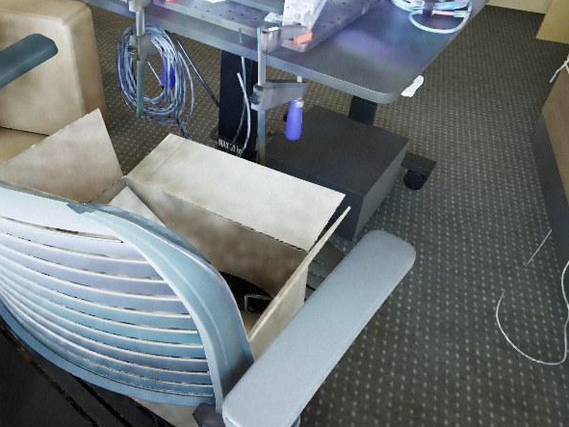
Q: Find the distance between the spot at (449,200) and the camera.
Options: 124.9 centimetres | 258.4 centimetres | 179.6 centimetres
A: 179.6 centimetres
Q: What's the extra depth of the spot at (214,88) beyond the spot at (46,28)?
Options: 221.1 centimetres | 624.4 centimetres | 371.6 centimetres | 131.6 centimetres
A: 131.6 centimetres
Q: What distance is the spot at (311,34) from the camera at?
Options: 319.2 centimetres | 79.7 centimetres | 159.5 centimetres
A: 79.7 centimetres
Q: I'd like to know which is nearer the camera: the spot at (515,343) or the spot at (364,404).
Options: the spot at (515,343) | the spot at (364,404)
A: the spot at (364,404)
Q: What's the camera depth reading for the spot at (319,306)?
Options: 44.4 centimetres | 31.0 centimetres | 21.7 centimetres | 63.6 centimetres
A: 44.4 centimetres
